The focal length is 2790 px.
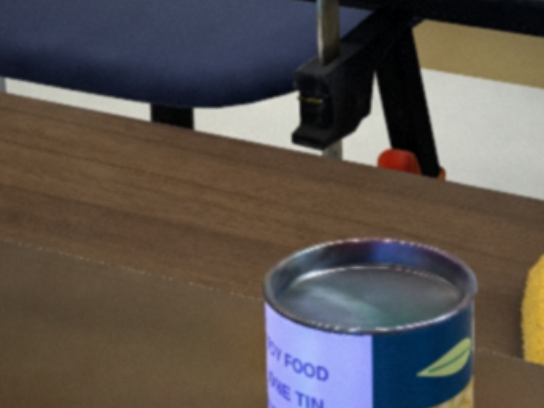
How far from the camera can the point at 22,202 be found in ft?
4.490

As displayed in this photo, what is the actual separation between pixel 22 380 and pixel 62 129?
554 mm

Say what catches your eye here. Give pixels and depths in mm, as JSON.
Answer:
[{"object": "corn can", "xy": [351, 315], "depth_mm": 840}]

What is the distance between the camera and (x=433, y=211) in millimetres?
1350

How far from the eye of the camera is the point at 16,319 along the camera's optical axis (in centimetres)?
95.2

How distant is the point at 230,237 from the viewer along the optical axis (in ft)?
4.351

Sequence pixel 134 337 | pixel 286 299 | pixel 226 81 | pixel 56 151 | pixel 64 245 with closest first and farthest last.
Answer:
pixel 286 299, pixel 134 337, pixel 64 245, pixel 56 151, pixel 226 81

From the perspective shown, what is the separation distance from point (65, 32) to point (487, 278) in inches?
42.23

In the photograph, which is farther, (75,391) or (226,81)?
(226,81)

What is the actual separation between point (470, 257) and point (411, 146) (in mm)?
299

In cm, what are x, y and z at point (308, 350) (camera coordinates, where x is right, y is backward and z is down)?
(1.1, -82.4, 4.3)

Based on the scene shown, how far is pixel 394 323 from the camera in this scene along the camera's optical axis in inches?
32.87

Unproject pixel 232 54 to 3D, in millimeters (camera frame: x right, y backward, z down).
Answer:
(-32, -2252, -120)

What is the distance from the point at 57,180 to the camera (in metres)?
1.393

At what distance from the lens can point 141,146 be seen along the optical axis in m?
1.432

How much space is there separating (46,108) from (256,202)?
0.171 metres

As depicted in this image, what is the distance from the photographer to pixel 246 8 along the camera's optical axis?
232.0 cm

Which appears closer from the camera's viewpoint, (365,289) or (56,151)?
(365,289)
